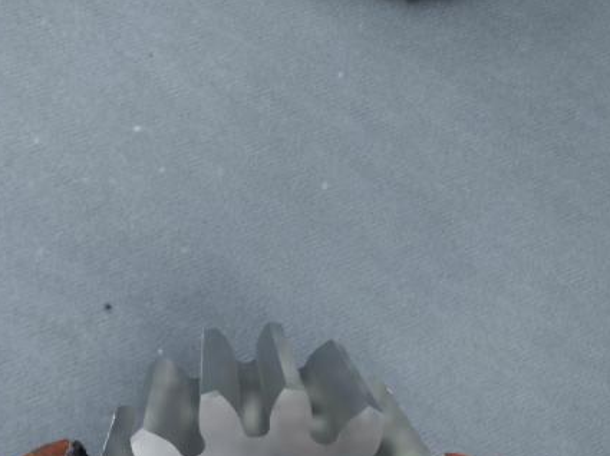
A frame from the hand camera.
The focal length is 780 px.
How much deeper does pixel column 455, row 85 sit in the image than pixel column 78, row 250? Tell me briefly. by 3.5 cm
How much deeper does pixel column 431, row 182 sit in the image than pixel column 415, row 450? Tell me briefly. by 12.9 cm
Would you say pixel column 109, row 85 sits under 7.8 cm away from the camera? Reply YES or NO. NO
What is the depth value of pixel column 362, row 313? Tell me briefly. Roughly 20.5 cm from the viewpoint.
Camera distance of pixel column 112, row 290? Tell me briefly. Approximately 18.7 cm.
How much distance lies between pixel column 112, row 290 and pixel column 431, row 182, point to point? Tell me briefly. Roughly 8.9 cm in a straight line.
Not the pixel distance, the real one: how far is pixel column 109, row 85 from pixel column 455, row 85? Tell me briefly. Looks like 9.4 cm.
How far is pixel column 362, row 313 from pixel column 78, row 250? Tell me briefly. About 7.4 cm apart.
